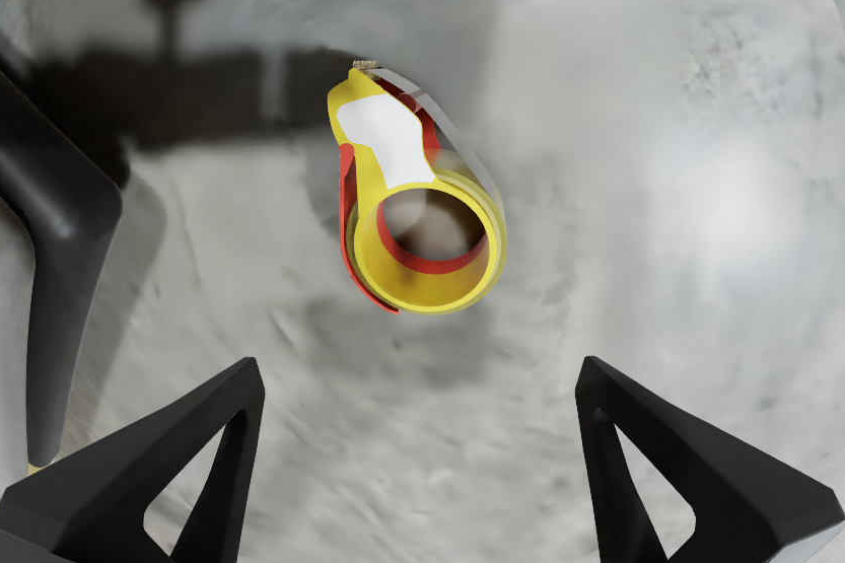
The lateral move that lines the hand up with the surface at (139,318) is eleven inches left.
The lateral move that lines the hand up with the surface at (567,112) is three inches right.
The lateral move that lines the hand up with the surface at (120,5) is nine inches left.
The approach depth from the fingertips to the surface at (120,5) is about nine inches.
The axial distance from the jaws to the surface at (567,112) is seven inches.
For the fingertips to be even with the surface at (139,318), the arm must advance nine inches.
